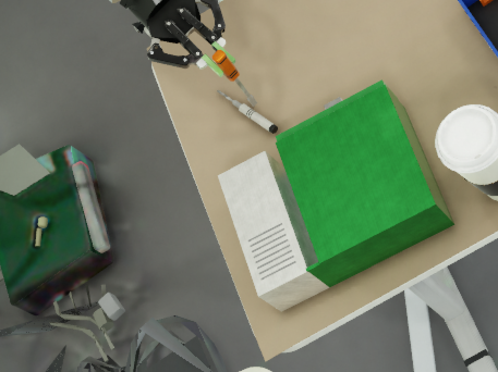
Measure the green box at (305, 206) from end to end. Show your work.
Real size ~ 29.0 cm
Endpoints: (239, 240), (422, 148)
Size in pixels = sqrt((422 - 239)**2 + (240 - 148)**2) = 205 px
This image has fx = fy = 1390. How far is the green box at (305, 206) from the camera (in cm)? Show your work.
Distance from the camera = focal length * real size / size in pixels = 1390 * 29.0 / 205 = 196.6 cm
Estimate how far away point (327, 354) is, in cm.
292.9
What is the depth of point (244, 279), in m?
2.02
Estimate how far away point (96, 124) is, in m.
3.39
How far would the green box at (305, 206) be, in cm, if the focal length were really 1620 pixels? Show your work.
Distance from the camera = focal length * real size / size in pixels = 1620 * 29.0 / 205 = 229.2 cm
